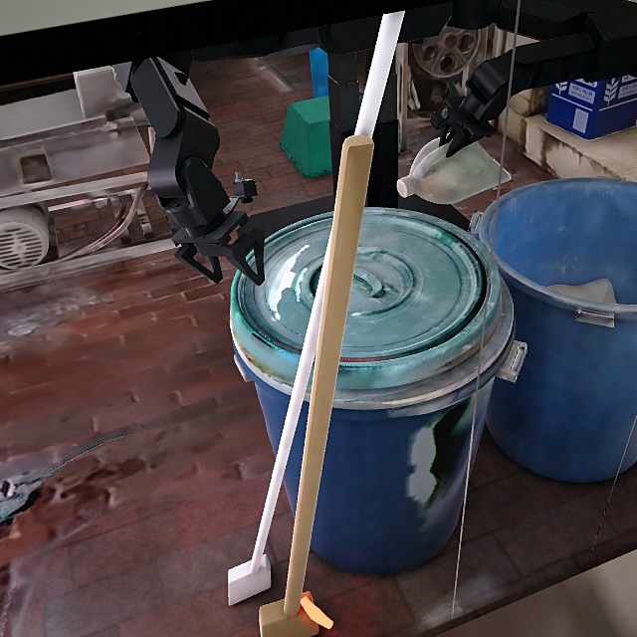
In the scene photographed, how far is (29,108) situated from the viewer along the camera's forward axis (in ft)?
6.69

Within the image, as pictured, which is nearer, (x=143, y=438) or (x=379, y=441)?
(x=379, y=441)

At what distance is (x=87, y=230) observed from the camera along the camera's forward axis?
245.2cm

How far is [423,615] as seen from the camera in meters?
1.25

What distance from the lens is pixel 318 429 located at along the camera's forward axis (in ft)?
2.79

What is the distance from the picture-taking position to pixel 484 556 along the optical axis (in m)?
1.33

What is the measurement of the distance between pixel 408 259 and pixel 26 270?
54.20 inches

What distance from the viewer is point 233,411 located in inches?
66.45

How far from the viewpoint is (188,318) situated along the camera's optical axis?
2.00 meters

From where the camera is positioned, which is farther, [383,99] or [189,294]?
[189,294]

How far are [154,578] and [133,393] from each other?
0.56 meters

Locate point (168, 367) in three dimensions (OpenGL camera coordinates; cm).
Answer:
(-41.2, -13.6, -183.4)

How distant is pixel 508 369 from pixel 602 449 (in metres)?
0.49

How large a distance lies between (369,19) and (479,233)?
46.0 centimetres

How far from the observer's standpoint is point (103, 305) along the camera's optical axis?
82.01 inches

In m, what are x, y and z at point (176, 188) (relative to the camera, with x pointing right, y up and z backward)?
(-0.180, 0.165, -0.847)

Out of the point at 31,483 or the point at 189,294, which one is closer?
the point at 31,483
